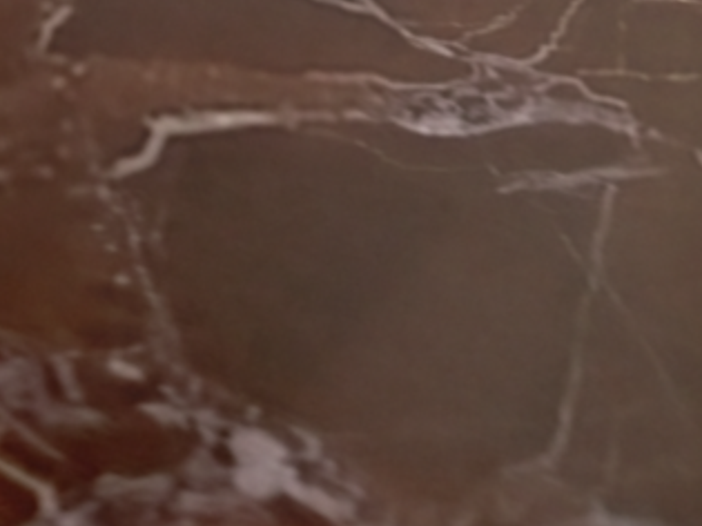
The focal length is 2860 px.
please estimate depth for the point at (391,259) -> The z-distance from the camera to the point at (391,259) is 0.454 metres.
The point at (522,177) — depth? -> From where the picture was taken, the point at (522,177) is about 0.479 metres away.
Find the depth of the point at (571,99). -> The distance from the camera to the point at (571,99) comes out to 0.501 metres.
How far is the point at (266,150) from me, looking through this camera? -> From the lens, the point at (266,150) is about 0.471 metres away.
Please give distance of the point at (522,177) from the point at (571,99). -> The distance from the point at (522,177) to the point at (571,99) is 0.027 metres.
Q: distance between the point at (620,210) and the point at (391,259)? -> Measured point to point, the point at (620,210) and the point at (391,259) are 0.045 metres apart.
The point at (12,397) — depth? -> The estimated depth of the point at (12,397) from the camera is 0.411 metres.
